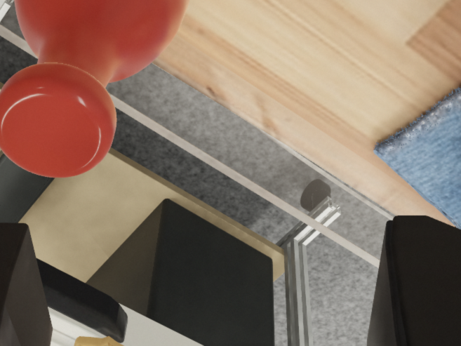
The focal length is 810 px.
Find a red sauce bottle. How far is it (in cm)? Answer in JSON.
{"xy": [106, 8], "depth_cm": 13.4}
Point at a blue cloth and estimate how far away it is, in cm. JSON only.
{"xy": [448, 133], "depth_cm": 24.3}
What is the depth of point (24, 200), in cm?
88.5
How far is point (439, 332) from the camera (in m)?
0.08
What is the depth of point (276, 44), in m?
0.23
